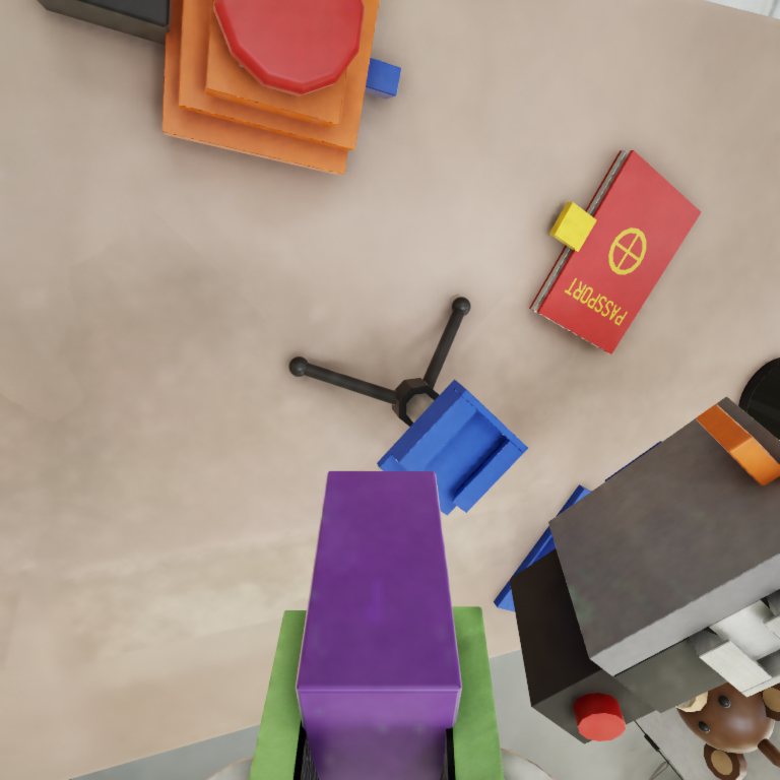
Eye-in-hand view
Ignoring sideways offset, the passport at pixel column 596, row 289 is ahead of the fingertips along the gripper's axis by 0.30 metres.
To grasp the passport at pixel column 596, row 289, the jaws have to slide right.
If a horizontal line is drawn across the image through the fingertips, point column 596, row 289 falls above it.
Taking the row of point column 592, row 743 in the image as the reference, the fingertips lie above it.
